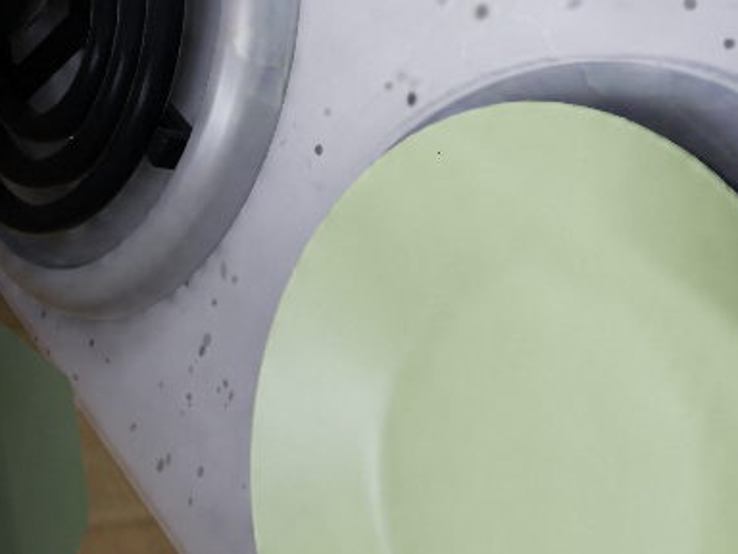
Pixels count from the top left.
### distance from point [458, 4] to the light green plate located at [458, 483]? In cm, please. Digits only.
8.1

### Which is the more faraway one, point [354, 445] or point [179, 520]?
point [179, 520]

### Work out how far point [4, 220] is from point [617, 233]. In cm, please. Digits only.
16.7

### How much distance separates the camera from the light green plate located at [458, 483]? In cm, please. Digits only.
17.7

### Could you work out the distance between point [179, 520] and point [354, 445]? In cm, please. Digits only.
8.1

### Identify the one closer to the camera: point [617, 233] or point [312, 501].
point [617, 233]

